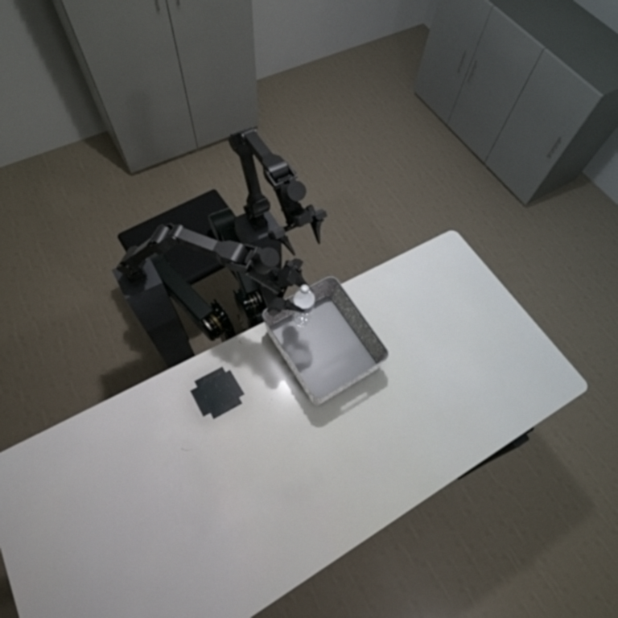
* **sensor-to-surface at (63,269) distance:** 2.66 m
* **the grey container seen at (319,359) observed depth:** 1.62 m
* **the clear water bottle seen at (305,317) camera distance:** 1.47 m
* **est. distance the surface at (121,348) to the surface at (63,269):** 0.62 m
